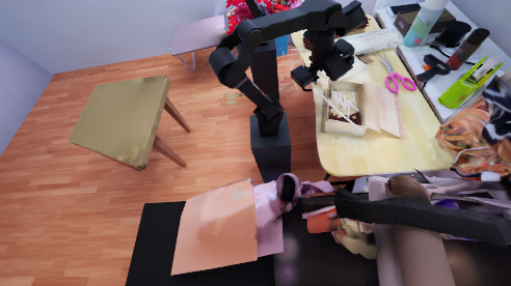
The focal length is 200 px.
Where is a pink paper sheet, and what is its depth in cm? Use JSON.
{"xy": [269, 244], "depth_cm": 50.5}
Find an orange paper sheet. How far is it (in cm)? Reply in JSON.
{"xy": [219, 226], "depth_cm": 60.4}
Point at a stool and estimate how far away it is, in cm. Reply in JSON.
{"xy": [117, 137], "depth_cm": 88.4}
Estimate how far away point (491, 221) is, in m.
0.358
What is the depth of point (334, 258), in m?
0.507
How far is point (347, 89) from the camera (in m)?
0.775
